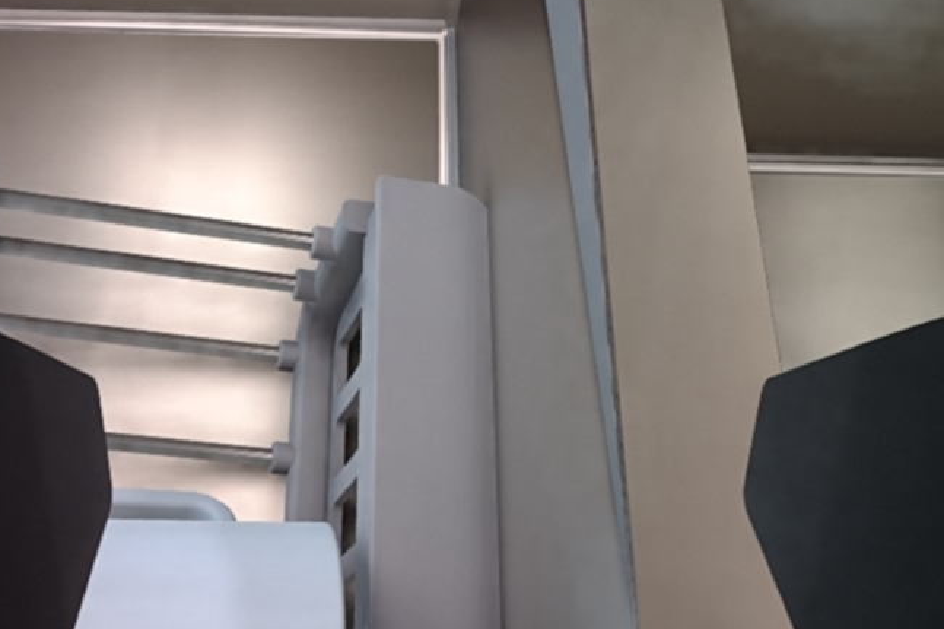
To reach point [922, 285], the hand has to go right.
Seen from the camera, the grey dish rack at pixel [400, 548] lies at a depth of 28.1 centimetres.
Horizontally, point [263, 9] is offset from the gripper to the left.
